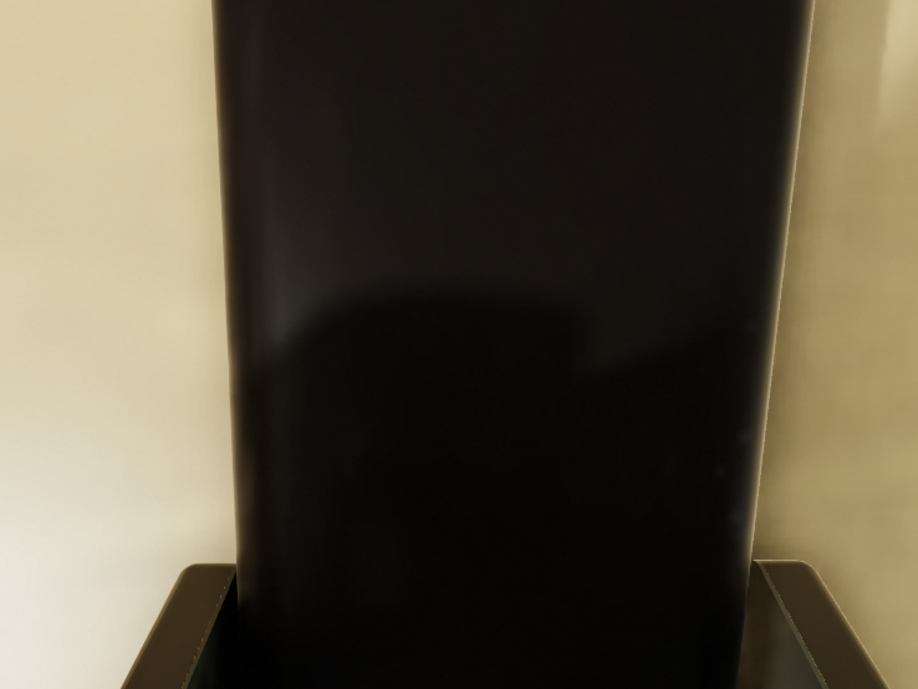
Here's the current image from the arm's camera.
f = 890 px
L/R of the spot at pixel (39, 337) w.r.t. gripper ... left
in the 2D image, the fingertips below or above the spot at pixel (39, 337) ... below
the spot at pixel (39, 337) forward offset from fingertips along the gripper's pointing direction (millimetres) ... 15
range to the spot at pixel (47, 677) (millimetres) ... 121
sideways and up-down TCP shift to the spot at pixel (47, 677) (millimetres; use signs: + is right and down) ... (-61, 16)
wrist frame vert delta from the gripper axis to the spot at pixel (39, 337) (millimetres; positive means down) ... -30
